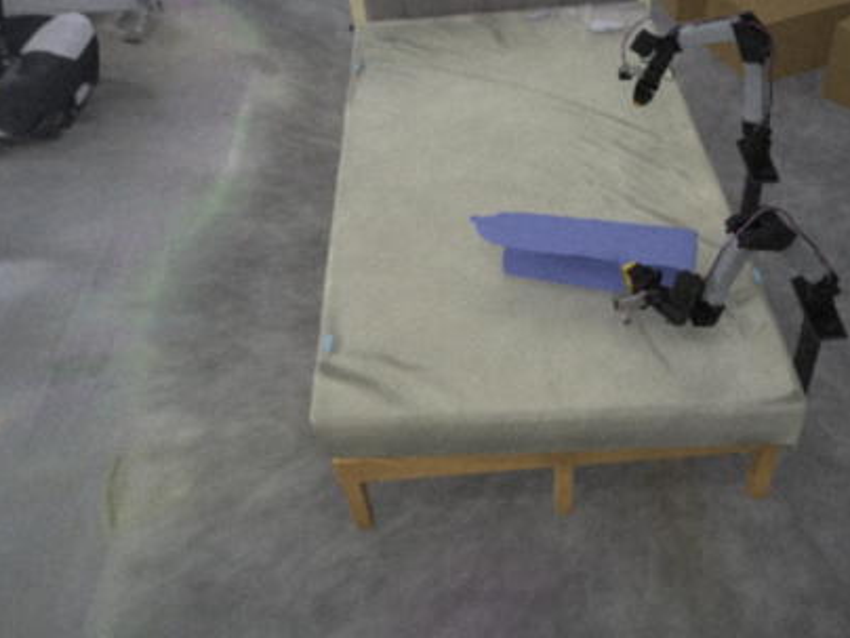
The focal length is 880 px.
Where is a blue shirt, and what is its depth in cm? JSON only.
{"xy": [545, 249], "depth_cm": 222.2}
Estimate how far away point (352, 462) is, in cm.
217.5
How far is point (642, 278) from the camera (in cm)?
208.7
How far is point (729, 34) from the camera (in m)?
2.466
